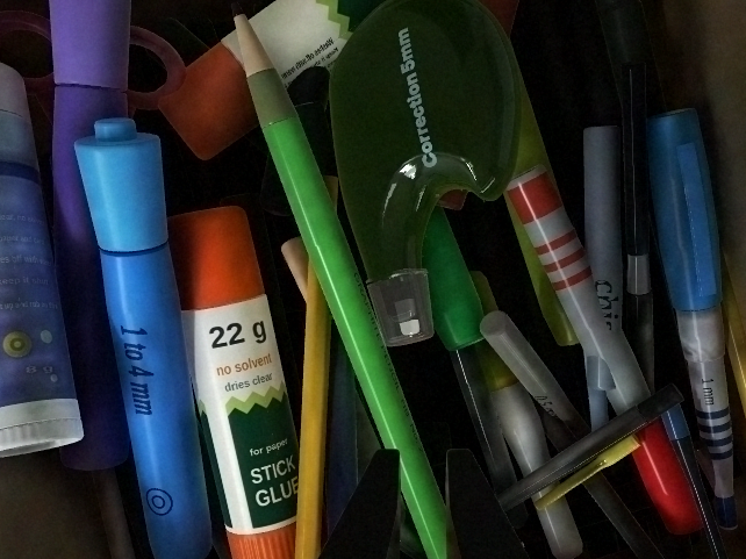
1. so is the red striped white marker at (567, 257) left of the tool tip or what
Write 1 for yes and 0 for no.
0
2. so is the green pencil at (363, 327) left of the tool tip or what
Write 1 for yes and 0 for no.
1
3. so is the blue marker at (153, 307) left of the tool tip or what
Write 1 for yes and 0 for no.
1
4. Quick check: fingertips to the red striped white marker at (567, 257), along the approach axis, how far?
81 mm
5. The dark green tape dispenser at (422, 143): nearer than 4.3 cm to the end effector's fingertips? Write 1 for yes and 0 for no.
0
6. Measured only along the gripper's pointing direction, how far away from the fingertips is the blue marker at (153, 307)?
53 mm
